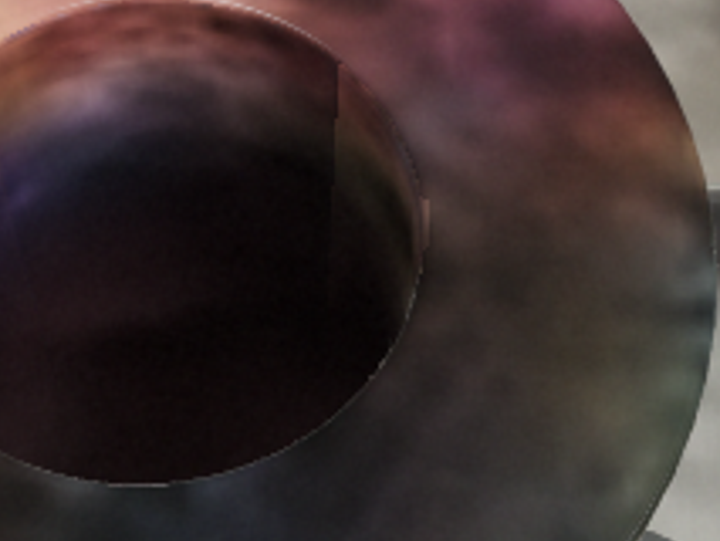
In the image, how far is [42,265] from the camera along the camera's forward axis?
0.16 m

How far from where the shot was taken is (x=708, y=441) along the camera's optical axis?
526mm

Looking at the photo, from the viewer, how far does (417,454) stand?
119mm

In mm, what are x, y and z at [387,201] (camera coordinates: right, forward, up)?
(2, 140, 5)

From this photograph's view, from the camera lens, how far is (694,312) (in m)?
0.12

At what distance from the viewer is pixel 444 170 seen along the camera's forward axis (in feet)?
0.42

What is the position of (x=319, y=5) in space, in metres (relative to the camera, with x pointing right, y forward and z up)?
(-0.003, 0.135, 0.020)

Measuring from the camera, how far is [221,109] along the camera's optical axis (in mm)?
148

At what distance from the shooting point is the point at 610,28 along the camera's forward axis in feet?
0.44

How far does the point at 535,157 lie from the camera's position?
0.13 m

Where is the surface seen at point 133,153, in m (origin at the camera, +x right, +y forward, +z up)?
(-0.019, 0.154, 0.010)

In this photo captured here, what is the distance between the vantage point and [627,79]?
133 millimetres
